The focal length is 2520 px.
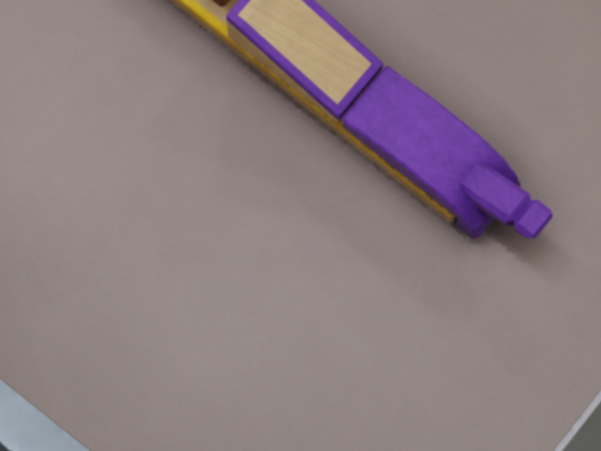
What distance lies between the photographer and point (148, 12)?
1.131 metres

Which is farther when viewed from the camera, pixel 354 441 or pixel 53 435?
pixel 53 435

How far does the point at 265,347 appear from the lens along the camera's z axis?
1100 millimetres

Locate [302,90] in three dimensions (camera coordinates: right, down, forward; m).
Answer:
(0.001, -0.059, 1.095)

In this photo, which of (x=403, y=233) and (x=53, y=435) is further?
(x=53, y=435)

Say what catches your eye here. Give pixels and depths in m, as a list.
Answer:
- purple curved toy block [483, 186]: 1.080 m

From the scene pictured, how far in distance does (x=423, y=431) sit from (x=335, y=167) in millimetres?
123

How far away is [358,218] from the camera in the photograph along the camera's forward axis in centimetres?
111.2

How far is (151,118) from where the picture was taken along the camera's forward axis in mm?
1121

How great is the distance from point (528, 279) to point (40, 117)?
0.747ft

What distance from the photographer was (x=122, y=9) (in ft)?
3.711

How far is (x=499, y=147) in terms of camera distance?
1.118 metres

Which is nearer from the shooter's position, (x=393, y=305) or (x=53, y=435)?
(x=393, y=305)

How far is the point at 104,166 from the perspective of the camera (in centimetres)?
111.6

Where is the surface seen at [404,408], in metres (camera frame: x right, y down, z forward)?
(0.045, 0.079, 1.095)

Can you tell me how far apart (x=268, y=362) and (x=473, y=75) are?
0.518 ft

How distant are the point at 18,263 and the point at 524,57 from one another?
242mm

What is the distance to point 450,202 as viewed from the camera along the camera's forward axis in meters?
1.083
